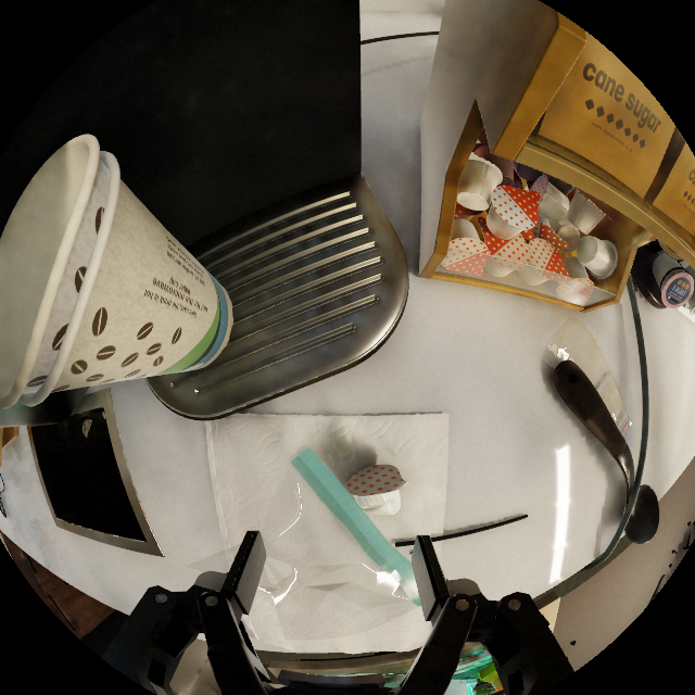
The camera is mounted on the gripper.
How far off is the paper cups at (x=159, y=324) from the clear plastic bag at (x=328, y=586) in centimetres? Roughly is fine. Number only. -> 20
Less than 8 cm from the camera: is that where the black spoon at (x=586, y=413) is? -> No.
dist the spot at pixel (x=172, y=163) to the creamer cup at (x=375, y=498) in centimetres? Roughly is fine. Number only. -> 22
Give me the range from the camera to the clear plastic bag at (x=328, y=586). Measure in centimetres. Roughly is fine. Number only. -> 15
Tell me the distance from the viewpoint to the creamer cup at (x=375, y=498). Measure in centimetres. Roughly is fine. Number only. -> 15
Would you say the paper cups at (x=159, y=324) or the spot at pixel (x=617, y=264) is farther from the camera? -> spot at pixel (x=617, y=264)
In this picture, how far from the camera is the drip tray at (x=310, y=301) in centimetres? Roughly is fine. Number only. -> 15
